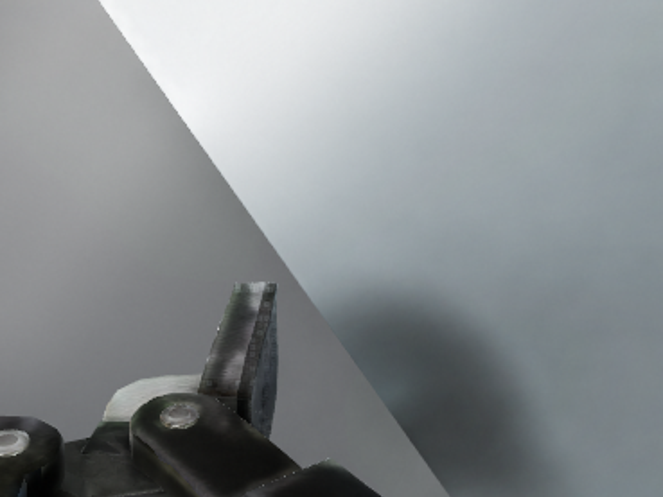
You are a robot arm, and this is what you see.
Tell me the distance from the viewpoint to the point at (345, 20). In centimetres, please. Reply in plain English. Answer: Approximately 30.7 cm.
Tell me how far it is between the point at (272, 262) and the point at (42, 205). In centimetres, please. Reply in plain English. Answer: They're about 12.4 cm apart.
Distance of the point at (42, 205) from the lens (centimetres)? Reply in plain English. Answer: The depth is 50.4 cm.
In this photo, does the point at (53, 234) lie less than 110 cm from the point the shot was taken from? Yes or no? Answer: Yes
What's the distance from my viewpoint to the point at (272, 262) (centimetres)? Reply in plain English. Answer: Its depth is about 49.8 cm.
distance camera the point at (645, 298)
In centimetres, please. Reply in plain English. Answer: 32.8 cm.
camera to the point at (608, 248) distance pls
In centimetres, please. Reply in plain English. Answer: 32.3 cm.
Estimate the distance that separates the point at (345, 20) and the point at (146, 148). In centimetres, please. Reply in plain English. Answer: approx 20.3 cm
